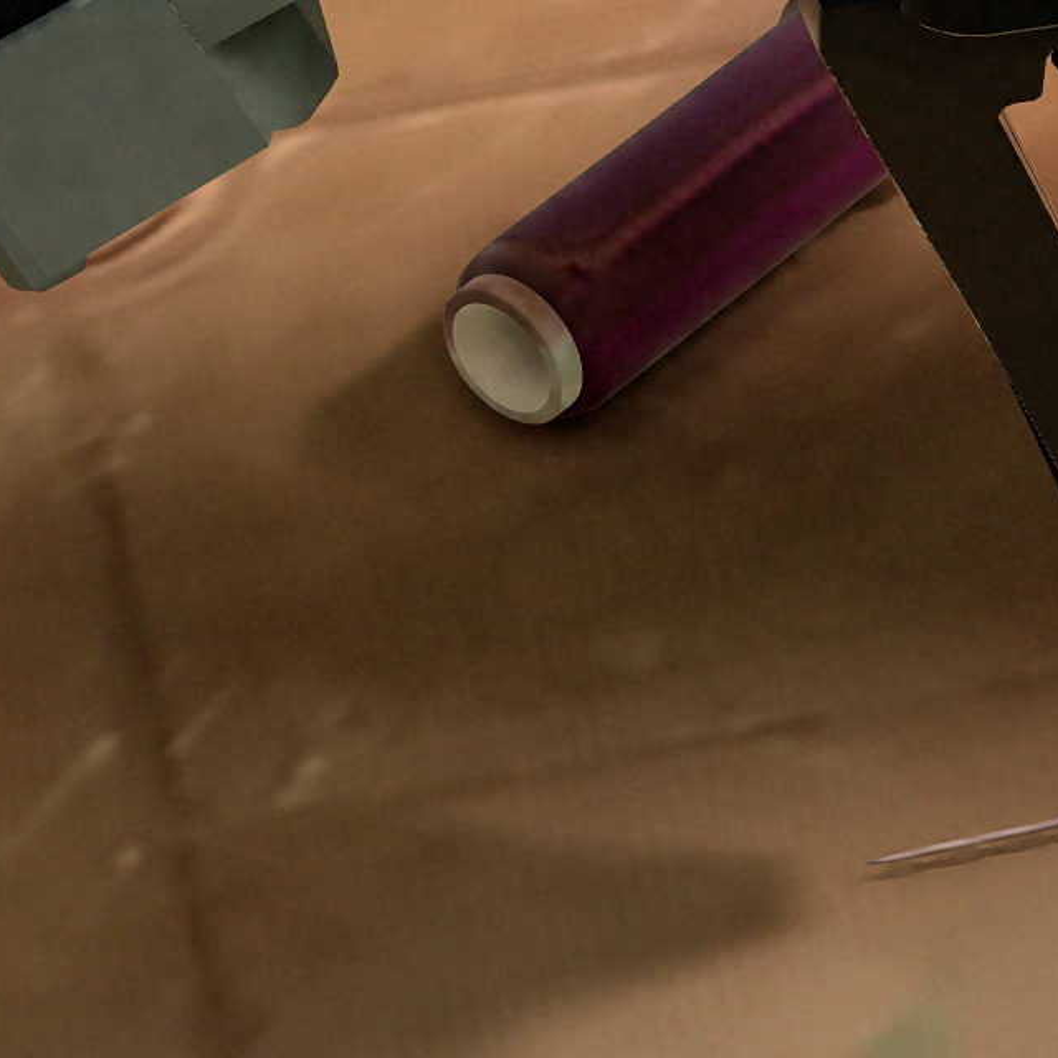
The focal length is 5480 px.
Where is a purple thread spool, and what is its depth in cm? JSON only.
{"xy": [731, 219], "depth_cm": 56.0}
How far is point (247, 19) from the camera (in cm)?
41.6
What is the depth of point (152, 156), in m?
0.423
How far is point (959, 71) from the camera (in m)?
0.425
